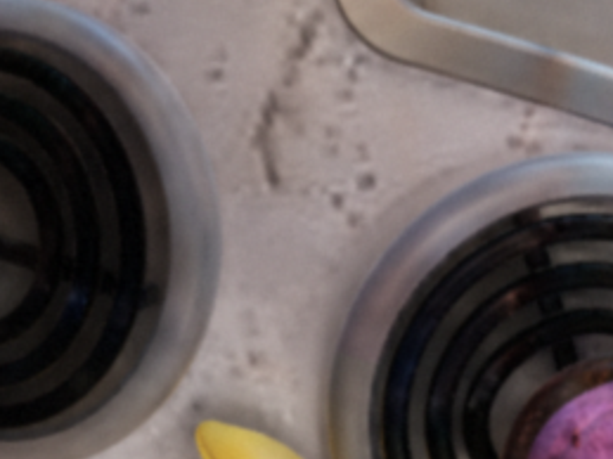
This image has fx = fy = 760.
Give me the range from the camera to the point at (209, 102). Give it in mm.
195
What is the distance between the camera and the point at (427, 429) in mm?
178
Depth estimate for the point at (287, 408), please. Give it in mm.
200
For this image, determine the depth of the point at (375, 152). Give it in mm.
192
Work out how far the point at (98, 15) is from the camera's viewpoint. Give it in mm.
196
